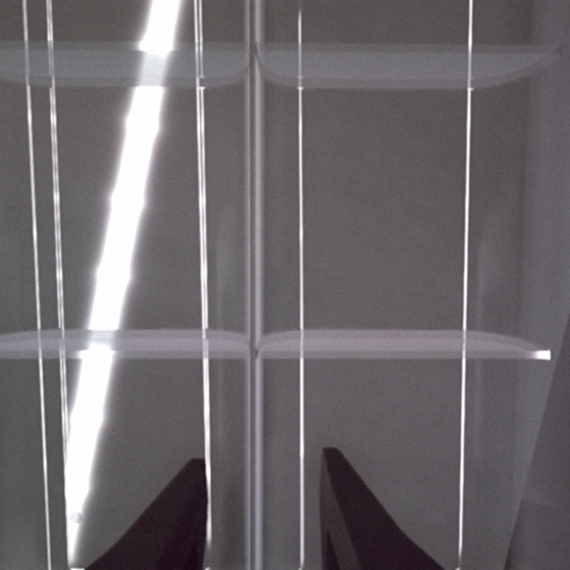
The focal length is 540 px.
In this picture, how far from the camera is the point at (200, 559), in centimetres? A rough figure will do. Roughly 10 cm.
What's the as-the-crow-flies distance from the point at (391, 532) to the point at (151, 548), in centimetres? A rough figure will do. Roughly 3 cm.
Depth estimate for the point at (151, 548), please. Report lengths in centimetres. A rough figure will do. Roughly 7 cm.
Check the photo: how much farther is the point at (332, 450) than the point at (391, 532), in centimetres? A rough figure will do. Roughly 3 cm.
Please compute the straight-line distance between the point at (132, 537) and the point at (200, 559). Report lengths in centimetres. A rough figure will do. Roughly 3 cm.
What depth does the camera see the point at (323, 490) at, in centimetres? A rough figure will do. Roughly 10 cm.
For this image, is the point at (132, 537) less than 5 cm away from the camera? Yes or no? No.
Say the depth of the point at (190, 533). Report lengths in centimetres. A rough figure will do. Roughly 9 cm.
